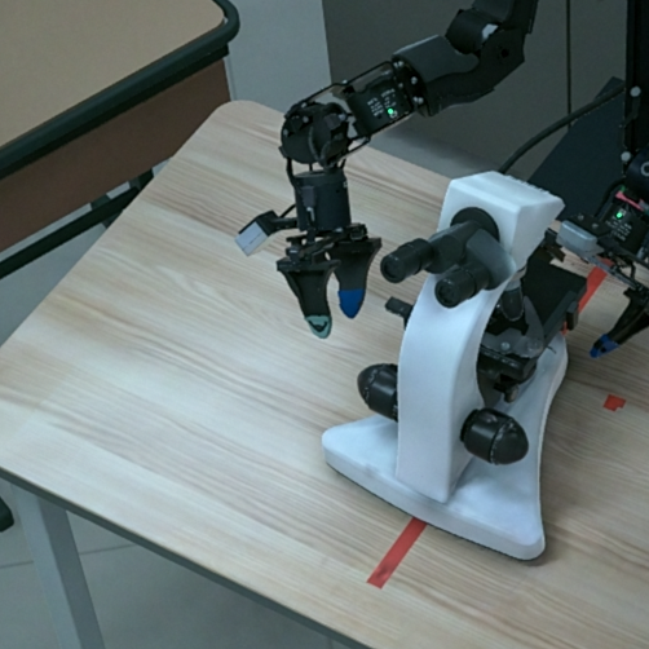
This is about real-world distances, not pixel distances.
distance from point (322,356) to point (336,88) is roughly 0.33 m
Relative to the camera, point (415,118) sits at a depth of 3.80 m.
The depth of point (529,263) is 2.46 m.
